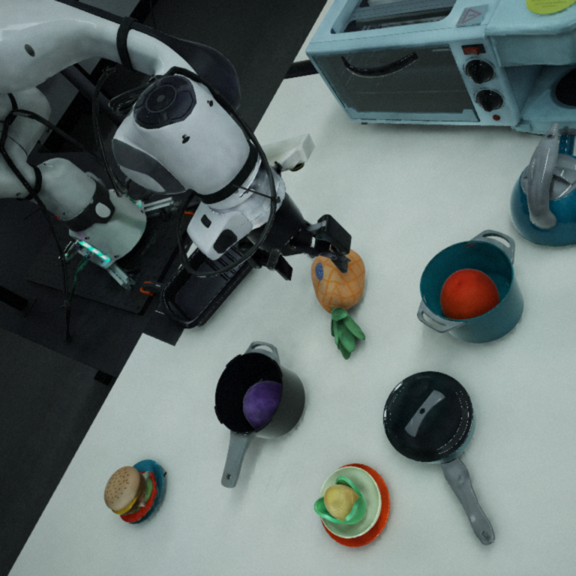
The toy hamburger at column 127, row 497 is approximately 3.1 inches in width.
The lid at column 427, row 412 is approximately 4.4 inches in width.
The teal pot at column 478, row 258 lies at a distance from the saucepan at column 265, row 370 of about 14.0 inches.
